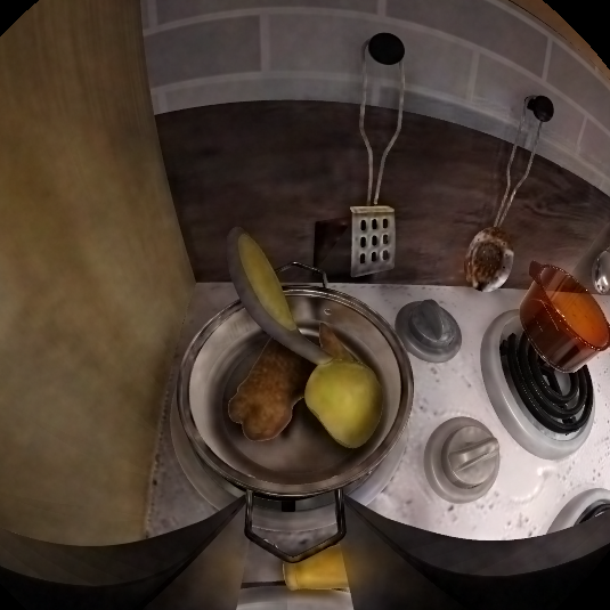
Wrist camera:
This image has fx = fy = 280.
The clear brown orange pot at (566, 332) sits 12.5 centimetres from the camera.
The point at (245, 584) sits 8.0 centimetres from the camera.
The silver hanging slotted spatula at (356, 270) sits 17.2 centimetres from the camera.
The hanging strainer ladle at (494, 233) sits 16.9 centimetres from the camera.
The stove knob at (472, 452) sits 11.0 centimetres from the camera.
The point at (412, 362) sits 17.1 centimetres from the camera.
